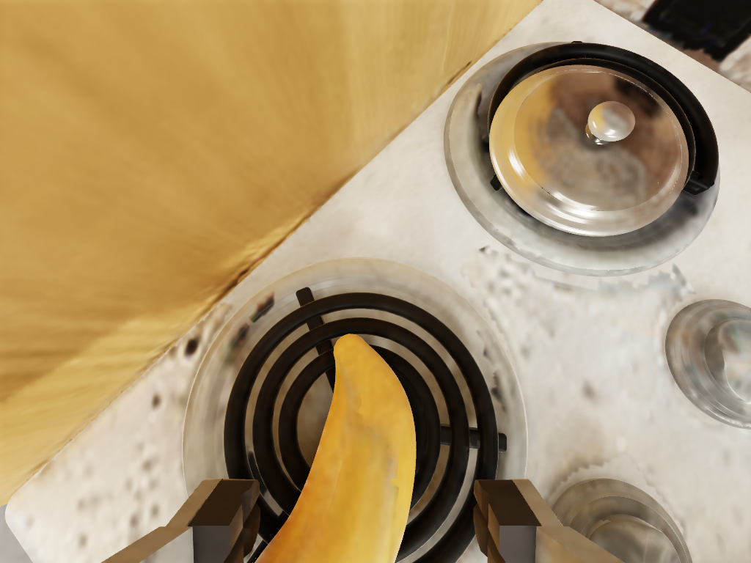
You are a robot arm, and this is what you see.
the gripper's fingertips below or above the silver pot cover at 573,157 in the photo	Below.
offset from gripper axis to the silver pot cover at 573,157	Right: 0.082 m and up: 0.111 m.
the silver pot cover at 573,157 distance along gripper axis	0.039 m.
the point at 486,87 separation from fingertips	0.184 m.
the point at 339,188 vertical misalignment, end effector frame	Up: 0.104 m.
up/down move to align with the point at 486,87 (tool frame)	Up: 0.158 m.
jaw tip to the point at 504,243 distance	0.110 m.
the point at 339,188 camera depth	0.143 m.
